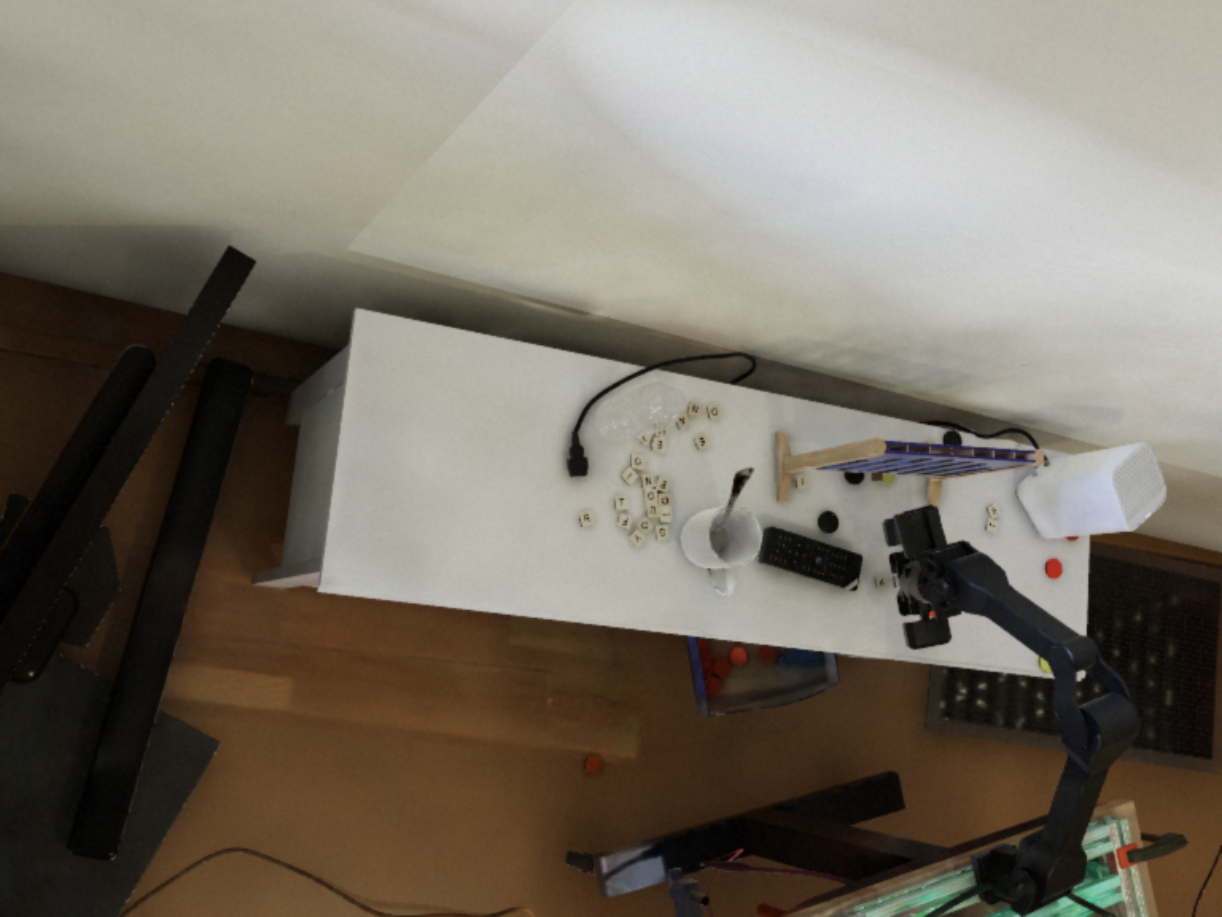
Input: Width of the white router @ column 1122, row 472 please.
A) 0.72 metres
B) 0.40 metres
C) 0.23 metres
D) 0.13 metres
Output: D) 0.13 metres
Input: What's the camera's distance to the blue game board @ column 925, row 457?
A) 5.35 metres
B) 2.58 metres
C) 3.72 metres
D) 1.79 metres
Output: D) 1.79 metres
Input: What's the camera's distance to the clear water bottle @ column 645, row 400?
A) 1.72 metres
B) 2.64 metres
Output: A) 1.72 metres
